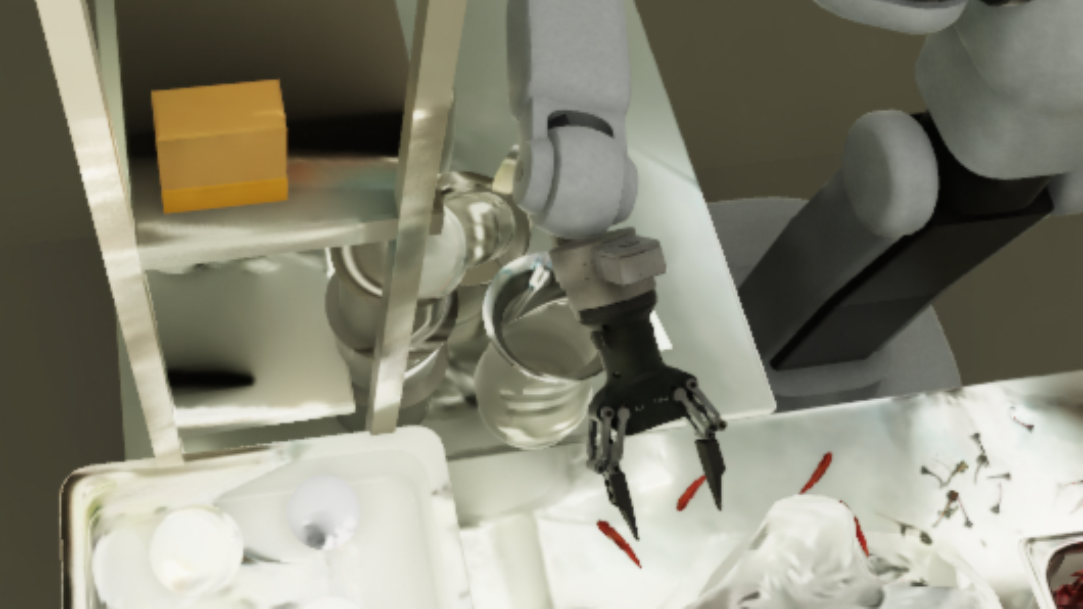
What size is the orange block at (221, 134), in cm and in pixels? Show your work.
Physical size ≈ 8.9 cm
Endpoints: (155, 141), (285, 128)
Size in pixels = √((285 - 155)² + (141 - 128)²) = 131 px
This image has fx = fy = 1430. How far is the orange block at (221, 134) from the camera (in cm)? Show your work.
Depth = focal length · physical size / size in pixels = 1430 · 8.9 / 131 = 97.2 cm
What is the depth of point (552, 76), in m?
1.21
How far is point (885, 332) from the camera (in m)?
2.00
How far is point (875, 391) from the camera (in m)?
2.13
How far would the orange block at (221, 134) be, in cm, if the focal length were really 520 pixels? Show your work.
Depth = focal length · physical size / size in pixels = 520 · 8.9 / 131 = 35.3 cm
